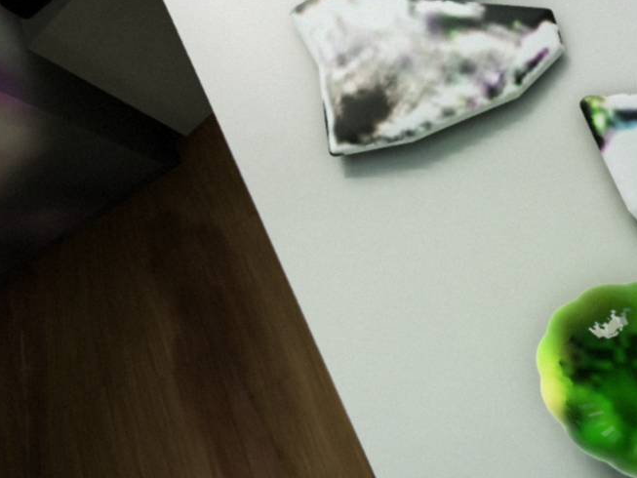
greater camera distance (point (x=600, y=280), point (x=388, y=329)) ... point (x=388, y=329)
line length point (x=197, y=452) to point (x=312, y=454) ... 0.31m
line length the flat irregular packet at (x=403, y=81) to point (x=145, y=316) ... 1.17m
point (x=153, y=388)–point (x=388, y=329) distance ... 1.12m
point (x=309, y=366) ↔ point (x=600, y=280) distance ... 0.88m
distance from camera to point (x=145, y=316) ... 1.23m
the flat irregular packet at (x=403, y=81)/point (x=153, y=388) farther from lens ... point (x=153, y=388)
point (x=309, y=366) distance to camera ... 1.02m
